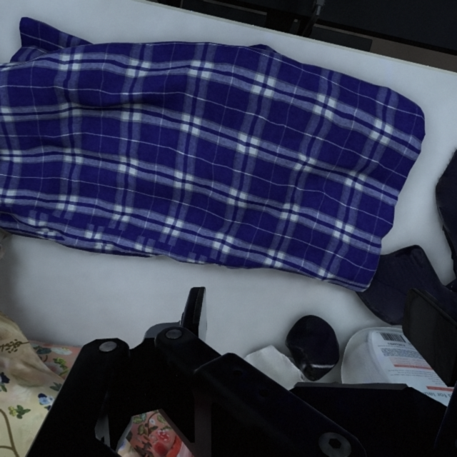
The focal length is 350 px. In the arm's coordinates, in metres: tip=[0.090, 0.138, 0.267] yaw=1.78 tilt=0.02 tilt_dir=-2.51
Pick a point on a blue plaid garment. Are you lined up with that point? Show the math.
Blue plaid garment: pixel (290, 182)
Where the gripper would land: (260, 195)
Offset right in the image ≈ 0.039 m
Offset up in the image ≈ 0.015 m
Image right, in the arm's axes = (cos(yaw), sin(yaw)) = (cos(1.78), sin(1.78)) = (-0.208, 0.978)
Image up, in the arm's axes = (-sin(yaw), cos(yaw)) = (-0.978, -0.208)
Move = offset right * image right + offset up * image up = 0.039 * (-0.208, 0.978) + 0.015 * (-0.978, -0.208) = (-0.023, 0.035) m
New position = tip + move = (0.090, 0.138) + (-0.023, 0.035) = (0.067, 0.173) m
Length of the move = sqrt((-0.023)^2 + 0.035^2) = 0.042 m
Lined up (within 0.02 m)? 0.042 >= 0.02, so no
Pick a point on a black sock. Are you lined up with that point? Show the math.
Black sock: pixel (303, 338)
Where the gripper would land: (260, 195)
Offset right in the image ≈ 0.065 m
Offset up in the image ≈ -0.198 m
Image right, in the arm's axes = (cos(yaw), sin(yaw)) = (cos(1.78), sin(1.78)) = (-0.208, 0.978)
Image up, in the arm's axes = (-sin(yaw), cos(yaw)) = (-0.978, -0.208)
Move = offset right * image right + offset up * image up = 0.065 * (-0.208, 0.978) + (-0.198) * (-0.978, -0.208) = (0.180, 0.105) m
New position = tip + move = (0.090, 0.138) + (0.180, 0.105) = (0.270, 0.243) m
Length of the move = sqrt(0.180^2 + 0.105^2) = 0.208 m
Lined up (within 0.02 m)? 0.208 >= 0.02, so no
